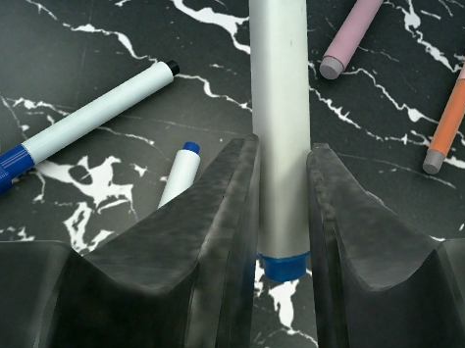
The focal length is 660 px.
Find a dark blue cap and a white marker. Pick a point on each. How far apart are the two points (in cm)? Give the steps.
Dark blue cap: pixel (8, 164), depth ≈ 24.0 cm
White marker: pixel (108, 103), depth ≈ 26.2 cm
Gap in the image plane ≈ 3.9 cm
Depth gap = 26.2 − 24.0 = 2.2 cm
Straight-line distance = √(gap in the image plane² + depth gap²) = √(3.9² + 2.2²) = 4.5 cm
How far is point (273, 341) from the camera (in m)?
0.252
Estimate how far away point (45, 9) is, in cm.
28.3
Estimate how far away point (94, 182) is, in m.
0.258
